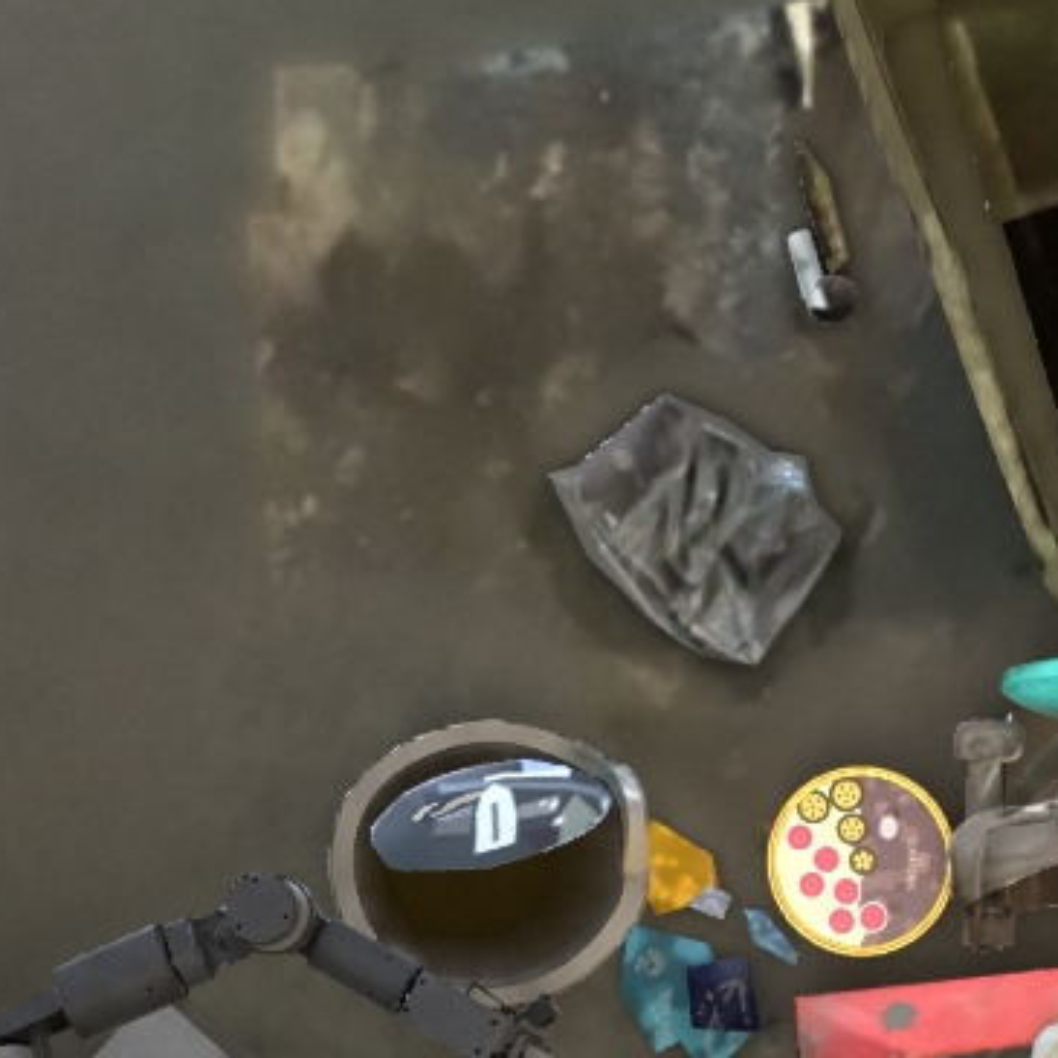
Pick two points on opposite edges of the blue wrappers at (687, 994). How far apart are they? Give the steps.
Physical size ≈ 12.8 cm
Edge pixels: (620, 984), (756, 1006)
Size in the image = √((756 - 620)² + (1006 - 984)²) = 138 px
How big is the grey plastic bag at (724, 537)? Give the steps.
Physical size ≈ 23.7 cm
Edge pixels: (600, 447), (806, 597)
Size in the image = √((806 - 600)² + (597 - 447)²) = 255 px
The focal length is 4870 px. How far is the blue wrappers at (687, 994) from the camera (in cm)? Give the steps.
Depth = focal length × physical size / size in the image = 4870 × 12.8 / 138 = 451.7 cm
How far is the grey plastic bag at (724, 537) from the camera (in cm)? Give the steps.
Depth = focal length × physical size / size in the image = 4870 × 23.7 / 255 = 452.6 cm
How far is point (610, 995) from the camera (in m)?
4.45
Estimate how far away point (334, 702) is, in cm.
449.9
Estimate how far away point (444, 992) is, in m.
3.93
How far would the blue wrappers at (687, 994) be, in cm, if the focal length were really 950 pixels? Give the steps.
Depth = focal length × physical size / size in the image = 950 × 12.8 / 138 = 88.1 cm
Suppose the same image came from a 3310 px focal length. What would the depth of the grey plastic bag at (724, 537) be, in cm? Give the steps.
Depth = focal length × physical size / size in the image = 3310 × 23.7 / 255 = 307.6 cm
